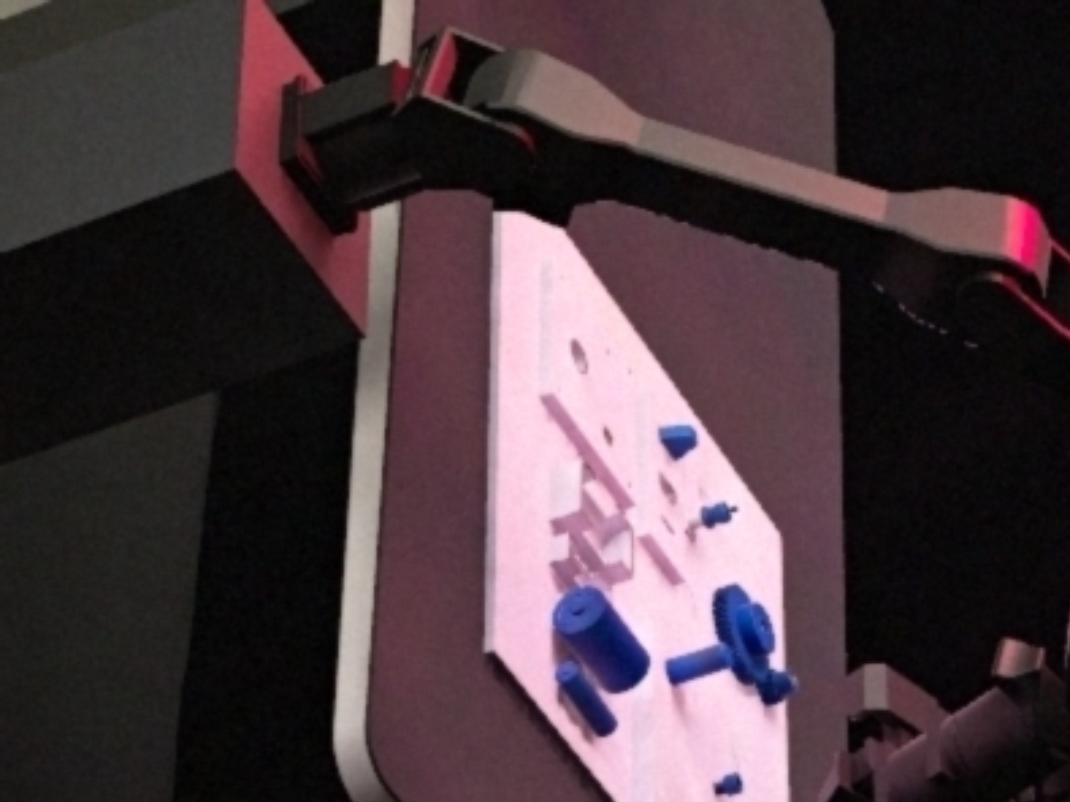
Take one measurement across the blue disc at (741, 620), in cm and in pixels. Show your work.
True size: about 6.2 cm
Opposite edges: (729, 585), (762, 682)
Size in pixels = sqrt((762 - 729)^2 + (682 - 585)^2) = 102 px
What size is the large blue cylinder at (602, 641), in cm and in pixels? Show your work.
True size: about 6.5 cm
Opposite edges: (566, 595), (636, 685)
Size in pixels = sqrt((636 - 566)^2 + (685 - 595)^2) = 114 px
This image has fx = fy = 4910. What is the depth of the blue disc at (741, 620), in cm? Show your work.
Depth = focal length * true size / size in pixels = 4910 * 6.2 / 102 = 298.5 cm
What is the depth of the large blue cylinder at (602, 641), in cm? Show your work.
Depth = focal length * true size / size in pixels = 4910 * 6.5 / 114 = 280.0 cm
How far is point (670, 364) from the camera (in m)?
3.05
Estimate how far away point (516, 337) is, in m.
2.79
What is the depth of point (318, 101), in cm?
257.0
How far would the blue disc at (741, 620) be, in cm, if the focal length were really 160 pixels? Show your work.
Depth = focal length * true size / size in pixels = 160 * 6.2 / 102 = 9.7 cm
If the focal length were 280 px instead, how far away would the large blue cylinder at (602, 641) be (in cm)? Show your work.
Depth = focal length * true size / size in pixels = 280 * 6.5 / 114 = 16.0 cm
